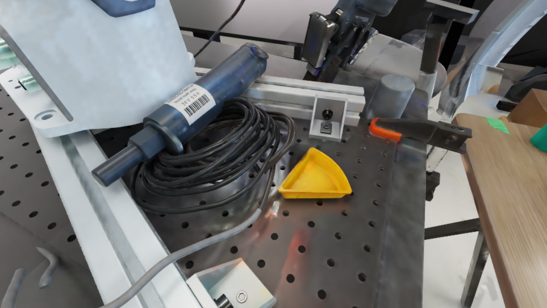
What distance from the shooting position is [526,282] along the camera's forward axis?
209mm

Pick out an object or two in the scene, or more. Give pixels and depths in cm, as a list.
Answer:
- grey cylinder (394,92): 29.2 cm
- grey cable (126,295): 11.6 cm
- dark blue cylinder (200,100): 22.8 cm
- dark cable (278,155): 20.8 cm
- yellow wedge tray (309,183): 24.0 cm

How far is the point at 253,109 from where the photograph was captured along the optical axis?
22.6 centimetres

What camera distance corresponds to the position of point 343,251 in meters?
0.197

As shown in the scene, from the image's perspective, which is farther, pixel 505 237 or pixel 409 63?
pixel 409 63

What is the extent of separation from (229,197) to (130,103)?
0.419 ft

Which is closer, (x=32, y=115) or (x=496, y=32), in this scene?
(x=32, y=115)

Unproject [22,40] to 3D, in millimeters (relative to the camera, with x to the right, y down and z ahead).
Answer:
(-176, -80, 166)

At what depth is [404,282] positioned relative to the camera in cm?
18.9

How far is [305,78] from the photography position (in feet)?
1.162

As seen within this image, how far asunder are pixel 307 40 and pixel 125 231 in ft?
0.923

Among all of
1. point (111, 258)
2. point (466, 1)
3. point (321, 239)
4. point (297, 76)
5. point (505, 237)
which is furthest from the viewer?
point (466, 1)

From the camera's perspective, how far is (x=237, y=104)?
24.6 cm

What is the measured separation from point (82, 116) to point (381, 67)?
980 mm

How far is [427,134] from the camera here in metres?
0.277

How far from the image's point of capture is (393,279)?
19.0cm

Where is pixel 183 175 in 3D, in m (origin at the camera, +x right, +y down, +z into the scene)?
(-0.076, 0.018, 0.198)

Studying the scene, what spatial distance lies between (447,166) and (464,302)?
731 millimetres
